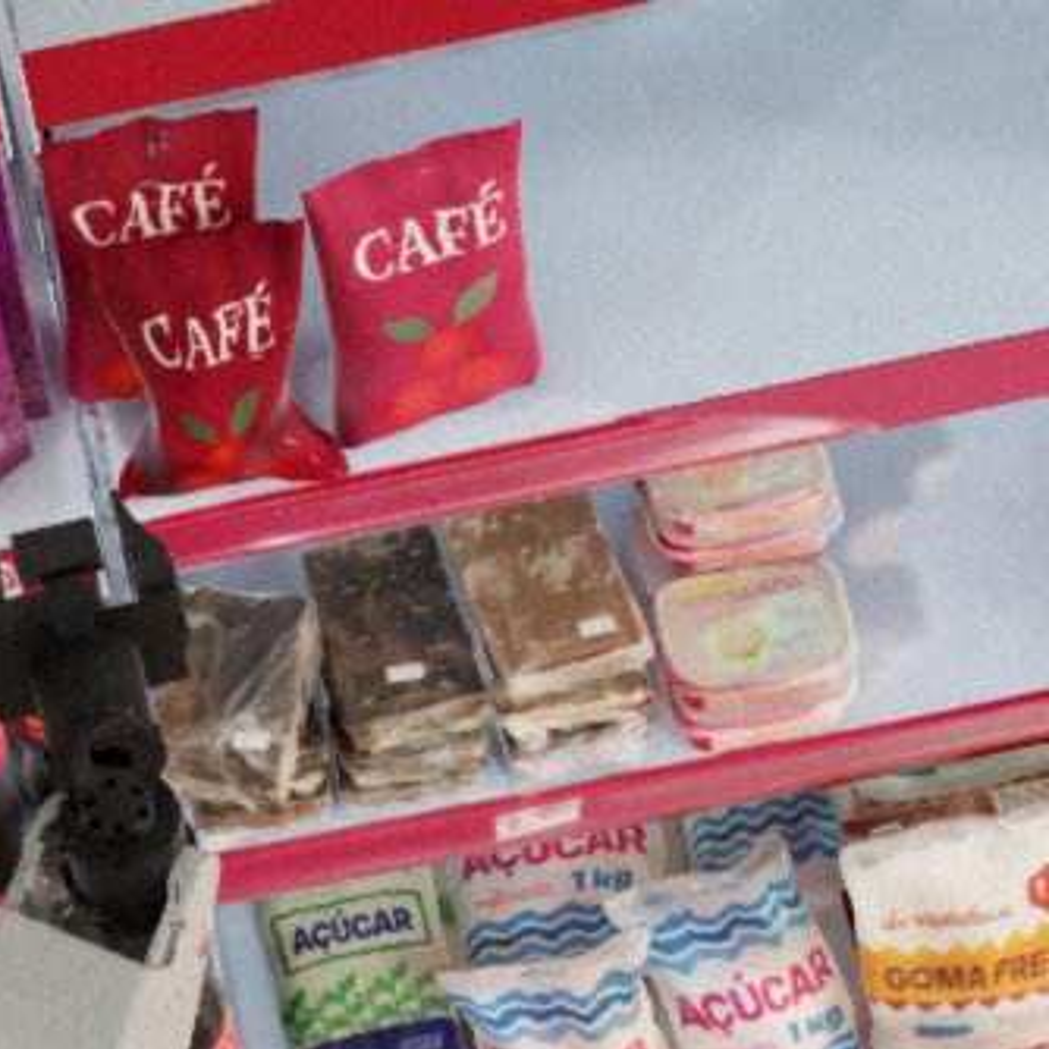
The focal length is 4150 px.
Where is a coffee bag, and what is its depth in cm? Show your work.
Position in the image: (409, 321)
Edges: (323, 300), (527, 271)
Span in the image = √((527 - 323)² + (300 - 271)²) = 206 px
Actual span ≈ 11.2 cm
Depth = focal length × actual span / span in the image = 4150 × 11.2 / 206 = 225.6 cm
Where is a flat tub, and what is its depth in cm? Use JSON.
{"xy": [827, 705], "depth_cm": 251.3}
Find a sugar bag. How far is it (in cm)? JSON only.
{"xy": [551, 1038], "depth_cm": 273.2}
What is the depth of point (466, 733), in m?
2.495
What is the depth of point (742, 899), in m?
2.762
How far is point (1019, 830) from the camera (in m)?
2.655
